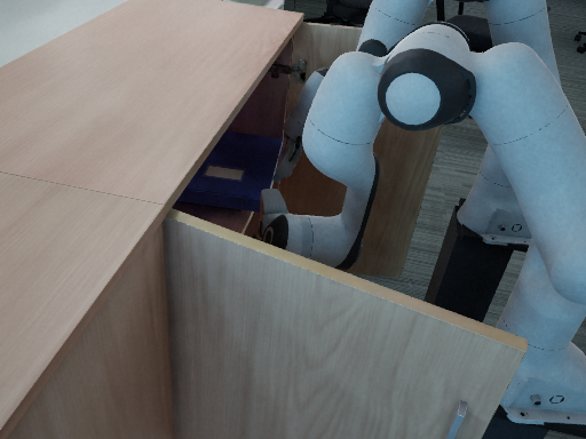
1. point column 226, row 389 or point column 446, row 384 nearer to camera
point column 446, row 384
2. Point column 356, row 415 or point column 348, row 288: which one is farther away from the camera?
point column 356, row 415
3. is point column 531, row 432 closer than 50 inches to the camera
Write 1 for yes and 0 for no.
1
4. Estimate the camera's range to point column 412, row 136. Give it in inches. Leave out the unit.
60.5
5. Less than 9 inches from the camera: is that where point column 363, row 303 is? Write 1 for yes and 0 for no.
0
